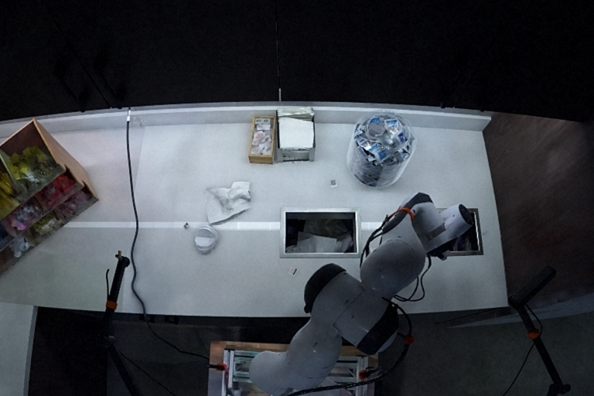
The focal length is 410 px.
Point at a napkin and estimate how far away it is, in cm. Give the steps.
Pixel: (302, 138)
Edges: (280, 132), (314, 132)
Apparent size = 314 - 280 = 34 px
Physical size ~ 12.2 cm
Depth = focal length * physical size / apparent size = 410 * 12.2 / 34 = 147.1 cm
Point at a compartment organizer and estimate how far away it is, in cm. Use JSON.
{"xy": [24, 168], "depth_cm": 112.6}
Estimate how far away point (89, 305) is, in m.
1.326
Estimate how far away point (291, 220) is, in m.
1.779
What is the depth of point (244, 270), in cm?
139.1
